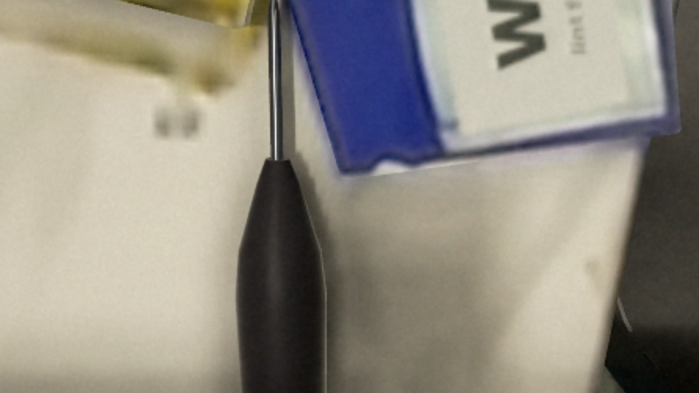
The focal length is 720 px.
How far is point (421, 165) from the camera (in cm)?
11.1
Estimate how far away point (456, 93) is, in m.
0.108
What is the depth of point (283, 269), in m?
0.106
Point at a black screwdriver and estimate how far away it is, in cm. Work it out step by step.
Location: (270, 279)
Endpoints: (238, 247), (320, 247)
Size in the image = 320 - 238 = 82 px
Physical size: about 1.2 cm
Depth = focal length * physical size / size in the image = 720 * 1.2 / 82 = 10.5 cm
